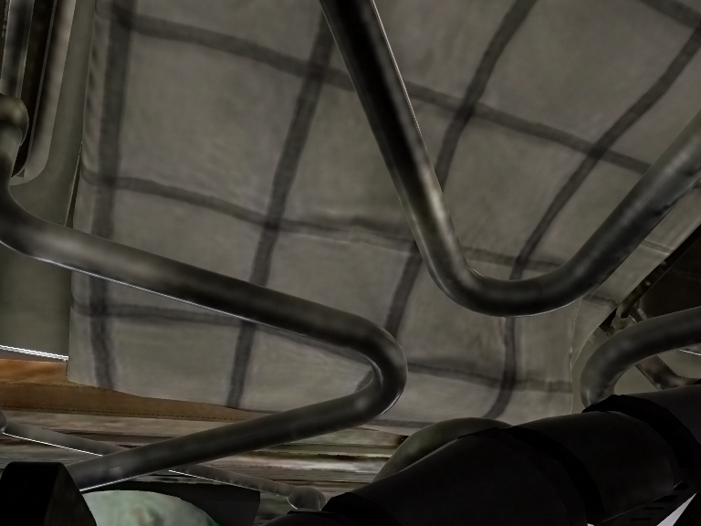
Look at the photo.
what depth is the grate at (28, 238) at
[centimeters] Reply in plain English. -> The depth is 12.4 cm.
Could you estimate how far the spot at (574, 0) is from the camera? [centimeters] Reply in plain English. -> Depth: 15.0 cm.
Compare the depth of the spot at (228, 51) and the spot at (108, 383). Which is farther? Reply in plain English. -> The spot at (108, 383).
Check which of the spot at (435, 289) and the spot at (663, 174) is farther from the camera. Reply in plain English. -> The spot at (435, 289) is more distant.
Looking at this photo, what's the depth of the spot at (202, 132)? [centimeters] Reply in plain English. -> Close to 15.6 cm.
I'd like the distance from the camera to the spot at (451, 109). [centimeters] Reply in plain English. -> That's 16.7 cm.
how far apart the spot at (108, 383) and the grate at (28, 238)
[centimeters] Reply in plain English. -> Best guess: 9.1 cm.
